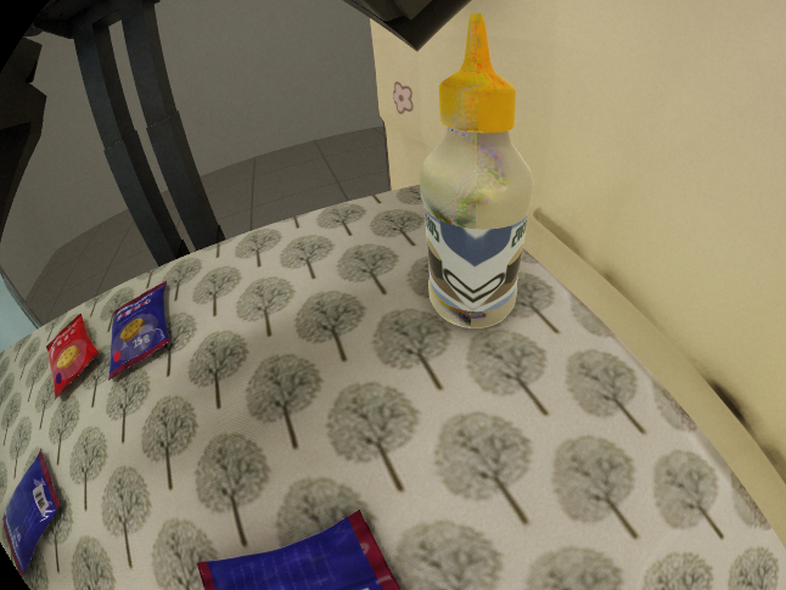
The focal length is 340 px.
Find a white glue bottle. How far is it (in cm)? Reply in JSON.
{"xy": [464, 241], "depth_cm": 16.8}
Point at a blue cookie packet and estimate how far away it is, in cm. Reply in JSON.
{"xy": [128, 335], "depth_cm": 20.1}
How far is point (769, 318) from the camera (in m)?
0.127
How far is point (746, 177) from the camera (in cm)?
11.6
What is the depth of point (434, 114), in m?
0.432
